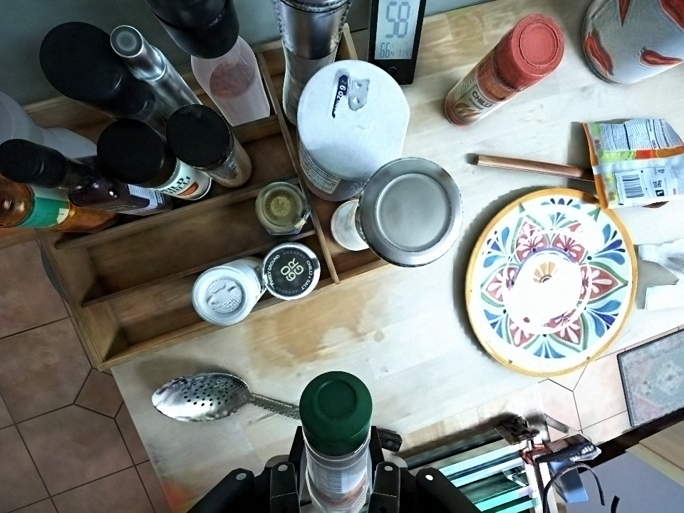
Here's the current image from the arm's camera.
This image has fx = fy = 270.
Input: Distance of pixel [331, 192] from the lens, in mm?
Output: 278 mm
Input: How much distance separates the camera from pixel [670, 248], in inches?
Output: 16.2 in
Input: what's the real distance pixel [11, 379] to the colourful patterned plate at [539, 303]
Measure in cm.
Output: 189.2 cm
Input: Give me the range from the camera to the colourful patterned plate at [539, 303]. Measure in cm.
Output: 39.2 cm
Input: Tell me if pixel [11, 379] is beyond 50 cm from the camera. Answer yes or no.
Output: yes
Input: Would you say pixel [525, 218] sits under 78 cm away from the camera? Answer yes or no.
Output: yes
